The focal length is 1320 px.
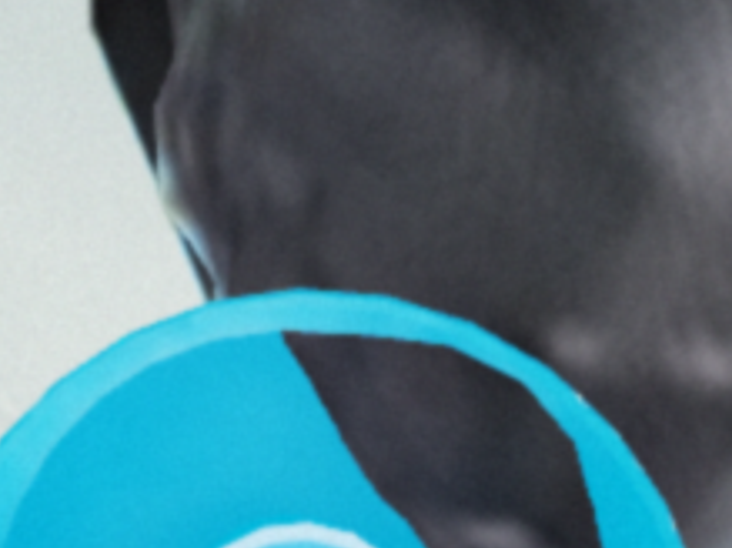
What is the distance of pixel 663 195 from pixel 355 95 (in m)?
0.03

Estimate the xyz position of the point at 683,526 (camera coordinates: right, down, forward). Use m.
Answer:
(0.024, 0.019, 0.104)

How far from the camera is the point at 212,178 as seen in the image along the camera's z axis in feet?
0.40

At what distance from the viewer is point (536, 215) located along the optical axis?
9.2cm

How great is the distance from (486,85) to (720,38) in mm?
18

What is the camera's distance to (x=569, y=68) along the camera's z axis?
89 mm

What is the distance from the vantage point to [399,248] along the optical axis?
103 millimetres

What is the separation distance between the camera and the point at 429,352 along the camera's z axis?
10.3cm

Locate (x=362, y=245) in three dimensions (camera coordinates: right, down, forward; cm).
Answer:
(0.0, -0.2, 10.7)

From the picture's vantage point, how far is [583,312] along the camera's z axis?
9.5 cm

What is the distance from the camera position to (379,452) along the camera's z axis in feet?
0.37

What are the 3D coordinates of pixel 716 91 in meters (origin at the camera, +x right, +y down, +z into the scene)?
(0.021, -0.011, 0.085)

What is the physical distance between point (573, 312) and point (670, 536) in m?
0.02

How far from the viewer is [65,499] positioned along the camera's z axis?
11.4 centimetres

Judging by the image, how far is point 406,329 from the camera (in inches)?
3.93
